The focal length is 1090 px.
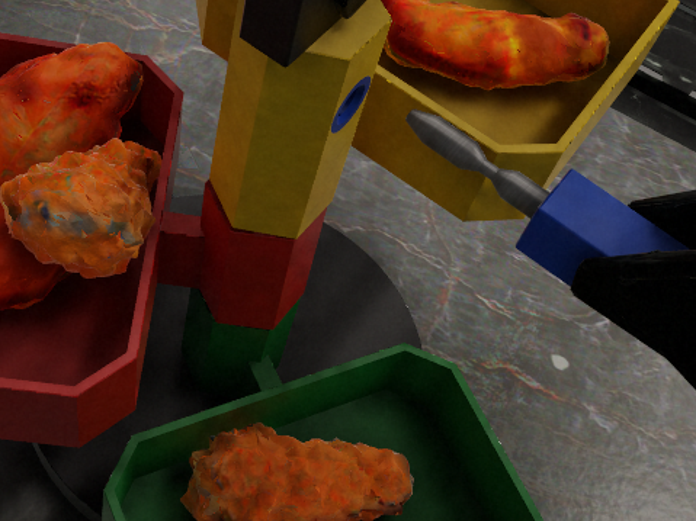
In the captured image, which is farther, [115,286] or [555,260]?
[115,286]

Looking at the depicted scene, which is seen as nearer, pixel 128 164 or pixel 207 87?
pixel 128 164

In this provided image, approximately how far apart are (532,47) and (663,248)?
0.102 metres

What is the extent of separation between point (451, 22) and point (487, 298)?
154 millimetres

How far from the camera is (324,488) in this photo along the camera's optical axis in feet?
1.158

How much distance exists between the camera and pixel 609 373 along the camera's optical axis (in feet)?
1.480

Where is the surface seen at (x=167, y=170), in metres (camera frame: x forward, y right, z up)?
(0.340, -0.056, 0.028)

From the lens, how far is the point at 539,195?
26.8cm

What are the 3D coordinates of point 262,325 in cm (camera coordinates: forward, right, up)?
(35.3, -2.8, -2.1)

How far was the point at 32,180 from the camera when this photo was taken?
0.992 feet

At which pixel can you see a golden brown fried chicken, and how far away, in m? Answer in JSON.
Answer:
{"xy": [82, 203], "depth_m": 0.299}

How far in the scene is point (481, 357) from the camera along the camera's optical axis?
443 millimetres

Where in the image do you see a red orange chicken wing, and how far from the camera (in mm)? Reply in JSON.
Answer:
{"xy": [414, 31], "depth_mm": 337}

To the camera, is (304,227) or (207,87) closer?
(304,227)

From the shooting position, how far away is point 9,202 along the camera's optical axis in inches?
12.12

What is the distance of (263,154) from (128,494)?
146 millimetres

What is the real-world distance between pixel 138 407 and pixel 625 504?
188mm

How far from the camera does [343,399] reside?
1.304 feet

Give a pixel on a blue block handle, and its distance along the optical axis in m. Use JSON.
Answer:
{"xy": [606, 225], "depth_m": 0.260}

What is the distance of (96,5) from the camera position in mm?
506
